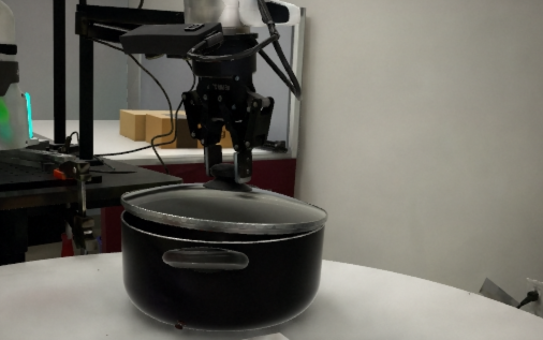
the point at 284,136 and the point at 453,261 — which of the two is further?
the point at 284,136

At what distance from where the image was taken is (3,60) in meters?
1.010

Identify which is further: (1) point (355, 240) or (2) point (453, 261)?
(1) point (355, 240)

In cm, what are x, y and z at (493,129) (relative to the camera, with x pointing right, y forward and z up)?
(60.6, 174.3, 11.1)

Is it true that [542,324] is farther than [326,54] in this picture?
No

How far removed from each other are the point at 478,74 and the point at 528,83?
0.162 meters

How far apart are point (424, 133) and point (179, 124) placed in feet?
3.038

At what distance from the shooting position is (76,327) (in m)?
0.686

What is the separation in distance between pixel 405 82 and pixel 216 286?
4.868 feet

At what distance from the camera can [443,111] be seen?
1.883 m

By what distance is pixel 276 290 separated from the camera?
679 mm

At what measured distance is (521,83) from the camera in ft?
5.463

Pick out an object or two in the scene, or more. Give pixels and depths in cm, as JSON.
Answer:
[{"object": "cardboard box", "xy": [134, 131], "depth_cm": 257.2}, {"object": "long black equipment", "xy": [279, 144], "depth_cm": 240.1}]

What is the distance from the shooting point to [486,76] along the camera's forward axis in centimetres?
175.3

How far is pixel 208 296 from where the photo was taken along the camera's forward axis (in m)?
0.661

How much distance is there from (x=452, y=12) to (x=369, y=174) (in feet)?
1.968

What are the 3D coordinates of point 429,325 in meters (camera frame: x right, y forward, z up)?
(0.182, 0.736, -0.179)

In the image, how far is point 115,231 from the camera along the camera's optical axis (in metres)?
2.086
